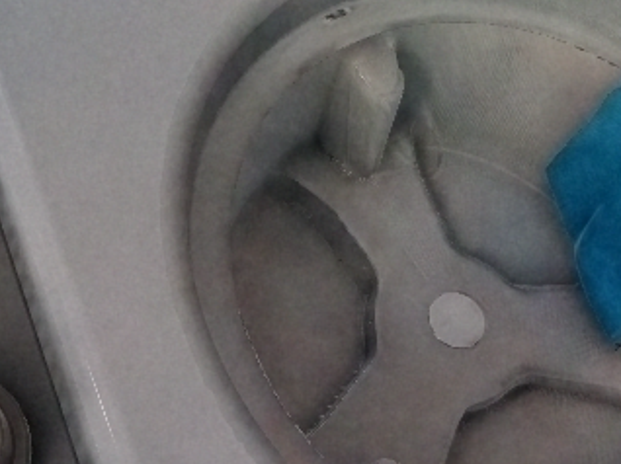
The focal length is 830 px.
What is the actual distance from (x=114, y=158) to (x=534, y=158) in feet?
0.831

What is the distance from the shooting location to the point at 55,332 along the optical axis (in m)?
0.251

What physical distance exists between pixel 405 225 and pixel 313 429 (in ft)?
0.359

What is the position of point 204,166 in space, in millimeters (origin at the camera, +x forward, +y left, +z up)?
(298, 38, 24)

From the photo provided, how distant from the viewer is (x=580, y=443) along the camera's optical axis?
1.256 feet

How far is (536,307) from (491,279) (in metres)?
0.025

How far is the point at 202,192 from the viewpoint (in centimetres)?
29.4

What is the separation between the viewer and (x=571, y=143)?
402 mm

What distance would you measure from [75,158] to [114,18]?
0.058m

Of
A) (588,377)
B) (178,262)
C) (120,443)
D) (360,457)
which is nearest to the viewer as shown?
(120,443)

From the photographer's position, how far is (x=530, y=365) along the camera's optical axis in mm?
382

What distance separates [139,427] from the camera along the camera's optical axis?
0.743ft

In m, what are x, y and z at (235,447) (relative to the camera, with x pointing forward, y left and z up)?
(0.229, 0.021, -0.059)

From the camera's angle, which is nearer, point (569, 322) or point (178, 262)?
point (178, 262)

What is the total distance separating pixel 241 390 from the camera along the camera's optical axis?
265 mm

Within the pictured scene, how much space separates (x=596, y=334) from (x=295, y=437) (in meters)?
0.193

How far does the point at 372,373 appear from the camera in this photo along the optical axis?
0.365m

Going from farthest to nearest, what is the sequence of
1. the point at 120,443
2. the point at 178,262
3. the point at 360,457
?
the point at 360,457, the point at 178,262, the point at 120,443

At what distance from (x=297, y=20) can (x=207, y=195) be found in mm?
86

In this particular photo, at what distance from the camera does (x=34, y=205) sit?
252mm

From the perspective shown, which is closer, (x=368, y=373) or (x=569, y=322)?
(x=368, y=373)

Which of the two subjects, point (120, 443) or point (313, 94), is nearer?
point (120, 443)

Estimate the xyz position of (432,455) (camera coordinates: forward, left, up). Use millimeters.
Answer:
(353, -52, -95)
